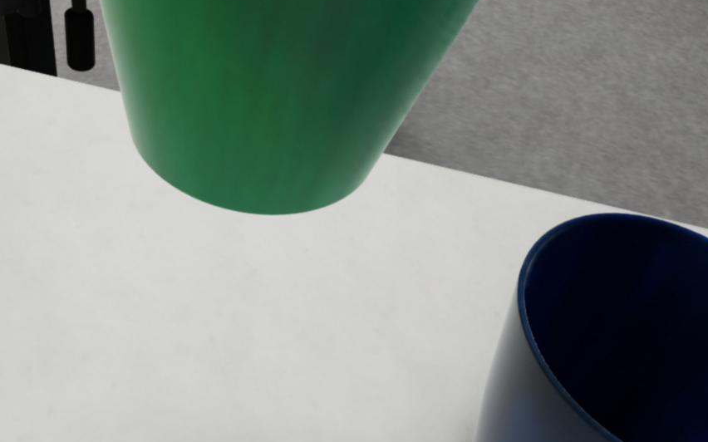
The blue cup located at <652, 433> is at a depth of 23.4 cm.
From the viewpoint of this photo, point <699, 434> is 21.9 cm away.
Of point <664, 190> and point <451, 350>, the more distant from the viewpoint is point <664, 190>.
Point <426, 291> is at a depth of 28.5 cm.
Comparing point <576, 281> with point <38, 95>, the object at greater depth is point <38, 95>.
